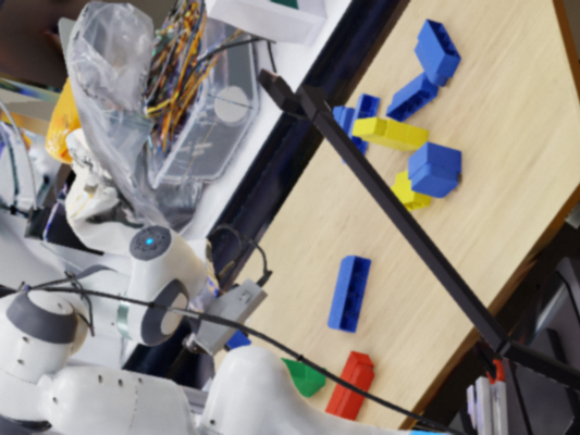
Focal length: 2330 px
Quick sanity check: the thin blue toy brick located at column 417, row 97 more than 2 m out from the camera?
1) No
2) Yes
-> 2
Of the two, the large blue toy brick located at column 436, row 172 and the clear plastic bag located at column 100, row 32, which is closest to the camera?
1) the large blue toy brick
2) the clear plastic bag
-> 1
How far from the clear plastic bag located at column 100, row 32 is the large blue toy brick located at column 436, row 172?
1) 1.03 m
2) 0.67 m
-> 1
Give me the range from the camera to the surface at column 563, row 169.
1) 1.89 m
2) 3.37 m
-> 2
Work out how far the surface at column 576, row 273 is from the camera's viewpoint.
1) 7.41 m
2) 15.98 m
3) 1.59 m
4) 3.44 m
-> 4
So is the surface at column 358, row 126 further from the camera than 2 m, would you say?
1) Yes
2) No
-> 1
